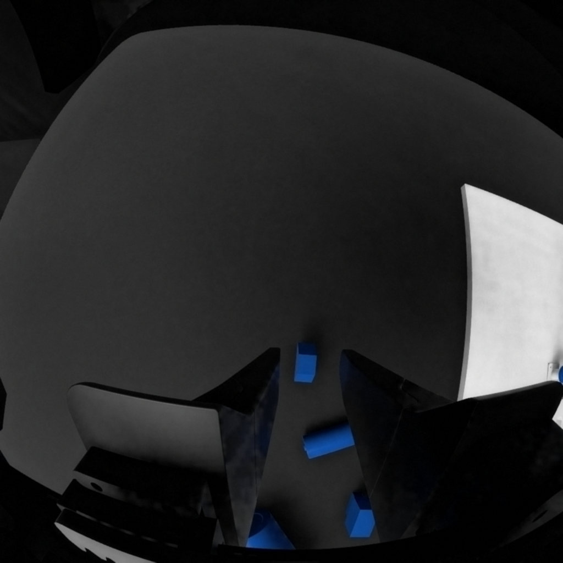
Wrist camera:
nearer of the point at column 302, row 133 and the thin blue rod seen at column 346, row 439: The thin blue rod seen at column 346, row 439.
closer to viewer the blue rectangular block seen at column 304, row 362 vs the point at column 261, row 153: The blue rectangular block seen at column 304, row 362.
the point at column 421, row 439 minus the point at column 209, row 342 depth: -11.4 cm.
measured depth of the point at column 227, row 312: 16.4 cm.
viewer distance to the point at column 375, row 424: 6.8 cm.
